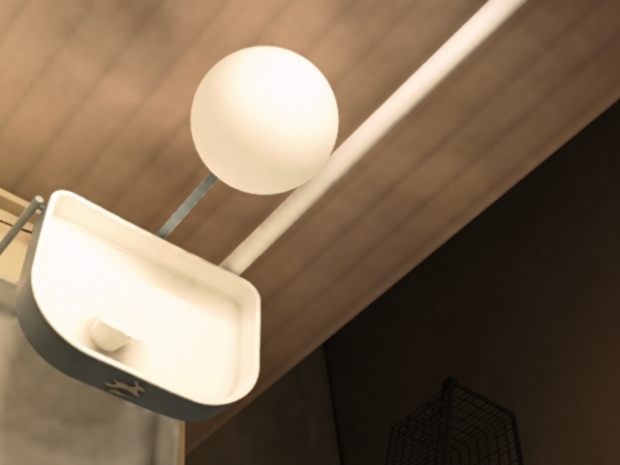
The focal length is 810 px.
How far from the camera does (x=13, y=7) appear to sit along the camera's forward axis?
3.798 ft

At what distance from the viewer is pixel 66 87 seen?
1252 millimetres

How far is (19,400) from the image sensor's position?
115.0 cm

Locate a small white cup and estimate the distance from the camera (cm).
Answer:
(108, 332), 99.9 cm

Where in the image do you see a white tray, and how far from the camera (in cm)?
(199, 328), 117.6 cm

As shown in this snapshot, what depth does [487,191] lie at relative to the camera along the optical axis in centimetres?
148.2

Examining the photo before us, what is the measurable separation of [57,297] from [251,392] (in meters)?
0.852

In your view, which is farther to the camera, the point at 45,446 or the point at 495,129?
the point at 495,129

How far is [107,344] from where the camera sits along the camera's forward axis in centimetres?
101.5

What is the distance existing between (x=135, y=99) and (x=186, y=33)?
5.61 inches

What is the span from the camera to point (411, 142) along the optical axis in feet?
4.561

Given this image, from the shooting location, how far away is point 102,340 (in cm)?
101.1

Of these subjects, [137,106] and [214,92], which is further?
[137,106]

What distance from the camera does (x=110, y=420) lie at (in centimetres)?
123.7

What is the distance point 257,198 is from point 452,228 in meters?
0.380

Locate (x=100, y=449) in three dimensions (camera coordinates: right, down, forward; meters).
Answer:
(-0.307, 0.318, 1.190)

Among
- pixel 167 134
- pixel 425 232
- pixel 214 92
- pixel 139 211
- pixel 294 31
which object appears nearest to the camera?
pixel 214 92

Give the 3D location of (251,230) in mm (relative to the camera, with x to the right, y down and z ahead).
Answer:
(-107, -4, 1487)

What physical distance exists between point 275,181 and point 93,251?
283mm
